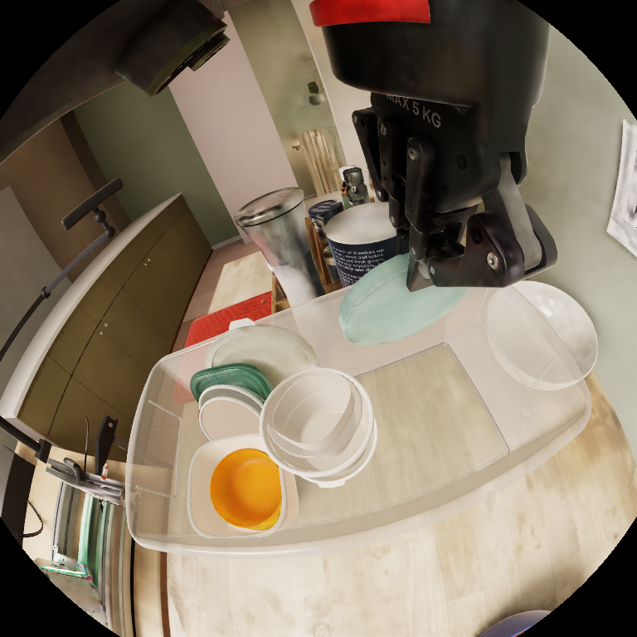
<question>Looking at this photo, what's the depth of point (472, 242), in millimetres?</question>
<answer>about 70 millimeters</answer>
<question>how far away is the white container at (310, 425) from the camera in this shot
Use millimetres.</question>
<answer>about 257 millimeters</answer>
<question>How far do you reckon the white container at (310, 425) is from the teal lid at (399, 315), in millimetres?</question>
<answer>about 148 millimeters</answer>
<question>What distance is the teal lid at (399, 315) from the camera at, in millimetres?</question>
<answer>about 201 millimeters</answer>
